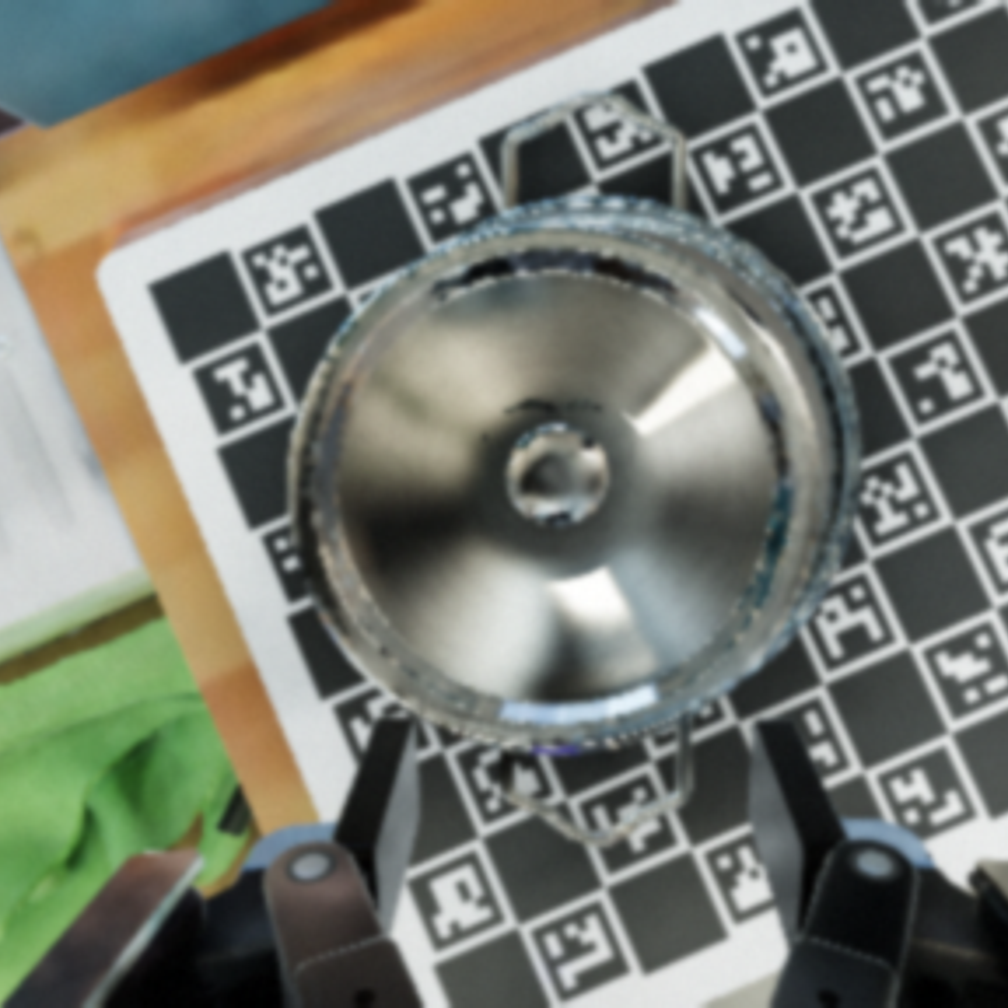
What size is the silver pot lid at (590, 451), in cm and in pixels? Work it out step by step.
Physical span ≈ 9.8 cm
Edge pixels: (367, 675), (741, 301)
Apparent span = sqrt((741 - 367)^2 + (675 - 301)^2) = 529 px
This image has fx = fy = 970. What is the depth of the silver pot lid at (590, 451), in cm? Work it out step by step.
Distance = focal length * physical span / apparent span = 970 * 9.8 / 529 = 18.0 cm
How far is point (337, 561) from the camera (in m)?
0.176
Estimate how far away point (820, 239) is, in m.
0.212
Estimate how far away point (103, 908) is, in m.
0.118
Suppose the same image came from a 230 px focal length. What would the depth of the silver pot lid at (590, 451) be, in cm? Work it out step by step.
Distance = focal length * physical span / apparent span = 230 * 9.8 / 529 = 4.3 cm
